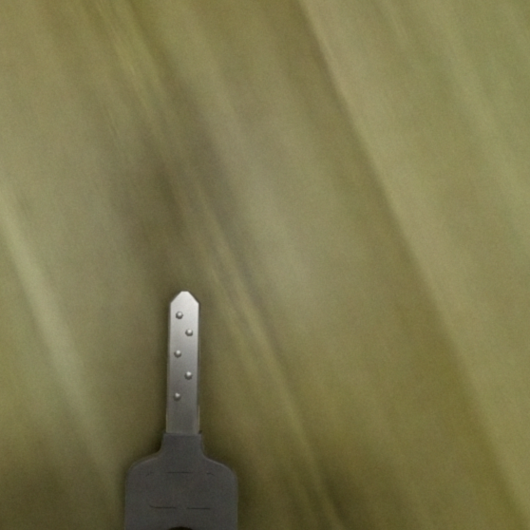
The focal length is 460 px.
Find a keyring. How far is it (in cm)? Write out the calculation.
Pixel: (161, 487)
Opposite edges: (126, 478), (237, 478)
Apparent size = 237 - 126 = 111 px
Actual size ~ 2.6 cm
Depth = focal length * actual size / apparent size = 460 * 2.6 / 111 = 10.8 cm
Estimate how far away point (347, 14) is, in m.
0.115
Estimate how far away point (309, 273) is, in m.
0.112
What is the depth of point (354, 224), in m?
0.112
